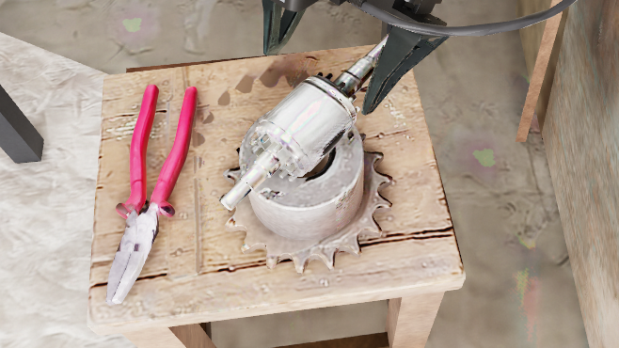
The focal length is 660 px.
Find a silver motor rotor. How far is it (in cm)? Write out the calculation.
Position in the image: (301, 127)
Opposite edges: (285, 97), (333, 146)
Span in pixels = √((333 - 285)² + (146 - 97)²) = 69 px
Actual span ≈ 5.2 cm
Depth = focal length × actual span / span in pixels = 660 × 5.2 / 69 = 49.7 cm
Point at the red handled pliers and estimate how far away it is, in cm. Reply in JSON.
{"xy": [137, 225], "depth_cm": 55.5}
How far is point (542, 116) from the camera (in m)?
1.15
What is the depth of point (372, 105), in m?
0.47
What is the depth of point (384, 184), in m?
0.59
